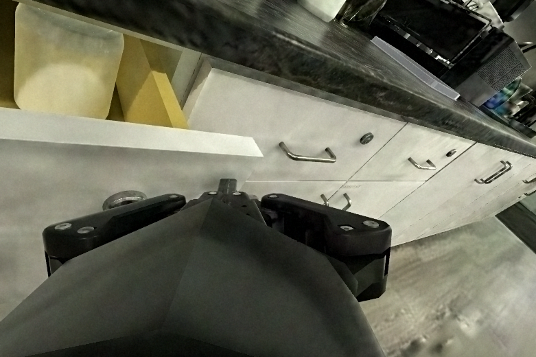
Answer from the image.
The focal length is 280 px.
Which way and how far, horizontally and vertically, to line the fingers up with the point at (239, 18)?

Right 0.6 centimeters, up 12.7 centimeters

Determine the axial distance between the fingertips and the point at (239, 18).

5.7 centimeters

Where is the point at (189, 3) left-right relative to the gripper fingers, and how far?

Left 2.9 centimeters

The point at (189, 3): still ahead of the fingertips after they advance 6 centimeters in the direction they face?

Nope

